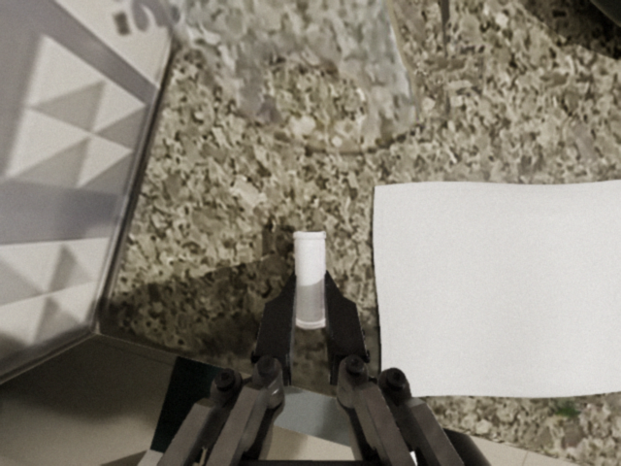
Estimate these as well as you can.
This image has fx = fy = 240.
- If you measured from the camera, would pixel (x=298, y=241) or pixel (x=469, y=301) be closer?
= pixel (x=298, y=241)
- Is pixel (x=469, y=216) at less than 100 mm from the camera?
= No.
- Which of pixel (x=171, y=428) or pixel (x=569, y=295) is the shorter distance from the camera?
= pixel (x=569, y=295)
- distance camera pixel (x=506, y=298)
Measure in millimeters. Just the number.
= 163
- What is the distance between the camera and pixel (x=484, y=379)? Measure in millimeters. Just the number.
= 167
